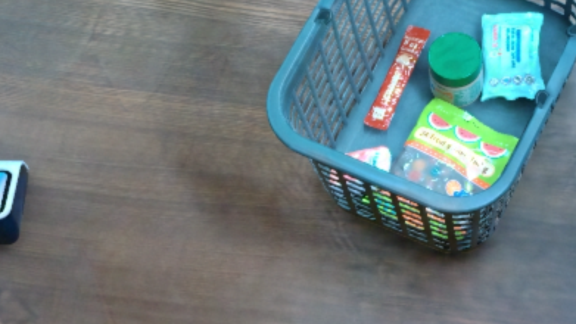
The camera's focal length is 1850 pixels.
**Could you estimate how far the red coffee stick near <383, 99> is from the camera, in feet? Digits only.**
7.8

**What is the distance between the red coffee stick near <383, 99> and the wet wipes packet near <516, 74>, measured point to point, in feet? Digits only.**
0.6

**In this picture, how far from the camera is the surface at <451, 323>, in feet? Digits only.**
7.5

